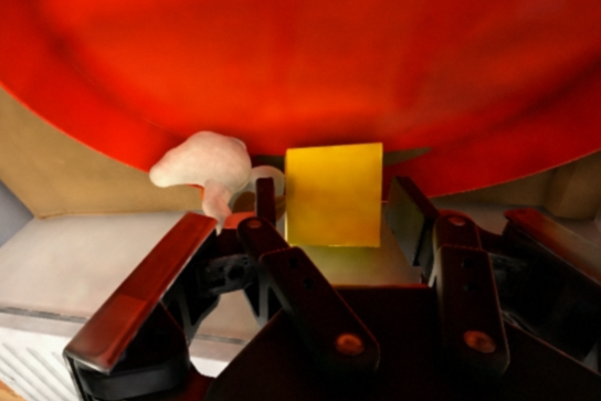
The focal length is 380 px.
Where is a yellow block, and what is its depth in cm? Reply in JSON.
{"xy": [351, 178], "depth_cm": 15.4}
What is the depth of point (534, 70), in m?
0.113
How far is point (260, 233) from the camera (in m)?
0.119
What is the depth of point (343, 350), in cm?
7.4
